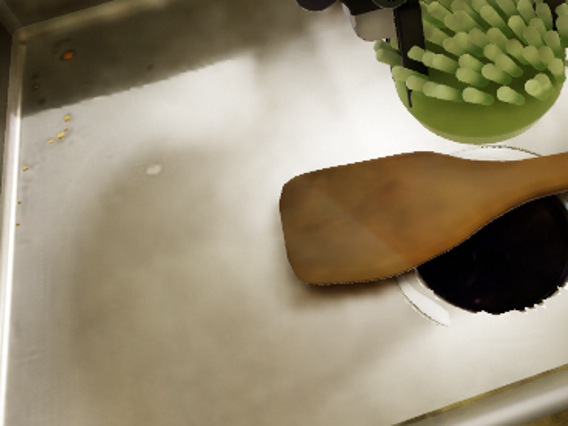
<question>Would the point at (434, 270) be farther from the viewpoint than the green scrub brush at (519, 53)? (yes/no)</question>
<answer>yes</answer>
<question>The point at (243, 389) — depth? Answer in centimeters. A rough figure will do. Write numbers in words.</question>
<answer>thirty-three centimetres</answer>
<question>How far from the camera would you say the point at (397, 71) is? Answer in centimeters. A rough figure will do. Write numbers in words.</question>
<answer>nineteen centimetres</answer>
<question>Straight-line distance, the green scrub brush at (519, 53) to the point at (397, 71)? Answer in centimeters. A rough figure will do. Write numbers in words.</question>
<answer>three centimetres</answer>
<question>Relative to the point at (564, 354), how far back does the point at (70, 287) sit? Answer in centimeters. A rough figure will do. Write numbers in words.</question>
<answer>eight centimetres</answer>
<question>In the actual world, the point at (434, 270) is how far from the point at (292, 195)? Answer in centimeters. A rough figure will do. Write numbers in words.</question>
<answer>nine centimetres</answer>
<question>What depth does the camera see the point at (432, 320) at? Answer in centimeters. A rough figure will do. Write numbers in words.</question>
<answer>thirty-two centimetres</answer>
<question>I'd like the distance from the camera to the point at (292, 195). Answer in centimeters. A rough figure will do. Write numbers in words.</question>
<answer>thirty-seven centimetres</answer>
